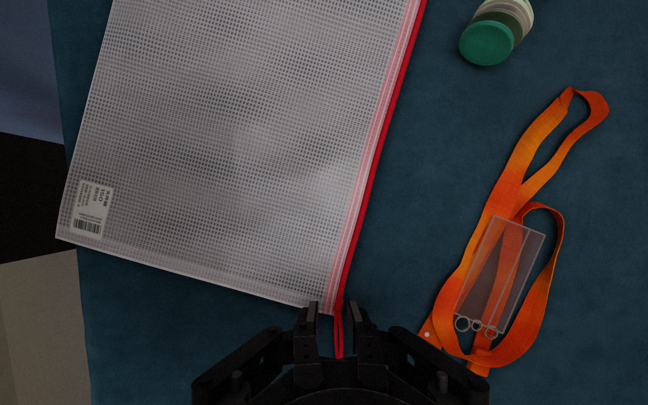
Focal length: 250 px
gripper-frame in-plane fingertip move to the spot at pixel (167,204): Left 138 millimeters and up 87 millimeters.
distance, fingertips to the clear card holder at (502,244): 151 millimeters.
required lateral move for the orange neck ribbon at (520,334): Right.
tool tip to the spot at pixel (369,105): 172 millimeters.
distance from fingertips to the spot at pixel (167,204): 164 millimeters.
